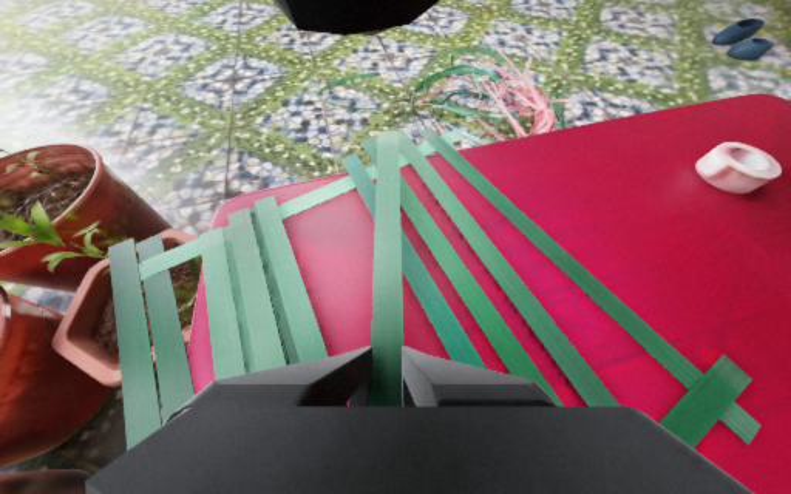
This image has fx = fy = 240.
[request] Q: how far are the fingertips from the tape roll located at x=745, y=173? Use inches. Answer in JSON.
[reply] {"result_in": 12.6}
